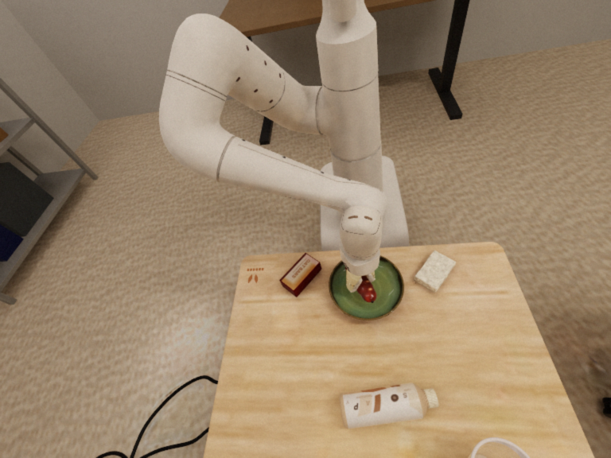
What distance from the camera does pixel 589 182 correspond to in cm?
144.9

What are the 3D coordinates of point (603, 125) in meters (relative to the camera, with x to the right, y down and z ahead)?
(1.693, -0.590, 1.661)

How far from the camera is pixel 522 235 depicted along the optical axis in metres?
1.34

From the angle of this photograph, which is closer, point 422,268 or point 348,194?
point 348,194

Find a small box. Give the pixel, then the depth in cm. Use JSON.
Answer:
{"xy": [303, 275], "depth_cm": 85.3}

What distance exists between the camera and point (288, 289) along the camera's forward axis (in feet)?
2.81

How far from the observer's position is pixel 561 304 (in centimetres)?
114.0

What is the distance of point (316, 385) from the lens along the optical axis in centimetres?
71.3

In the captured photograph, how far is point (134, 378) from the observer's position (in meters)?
1.26

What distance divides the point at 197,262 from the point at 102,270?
0.58 meters

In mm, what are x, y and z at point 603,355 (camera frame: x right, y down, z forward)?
(1037, 442, 1017)

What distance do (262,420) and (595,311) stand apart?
4.178 ft

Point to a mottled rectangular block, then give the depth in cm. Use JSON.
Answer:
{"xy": [429, 280], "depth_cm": 79.2}

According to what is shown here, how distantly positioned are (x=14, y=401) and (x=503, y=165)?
2.64 m

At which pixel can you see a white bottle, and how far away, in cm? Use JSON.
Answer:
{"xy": [398, 406], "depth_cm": 60.3}

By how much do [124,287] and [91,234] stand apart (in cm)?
56.5

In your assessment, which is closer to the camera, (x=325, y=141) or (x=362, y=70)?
(x=362, y=70)

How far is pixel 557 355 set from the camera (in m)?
1.04

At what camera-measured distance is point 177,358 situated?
128.0 cm

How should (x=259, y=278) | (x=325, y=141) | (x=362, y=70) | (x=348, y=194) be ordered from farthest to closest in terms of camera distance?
(x=325, y=141), (x=259, y=278), (x=362, y=70), (x=348, y=194)
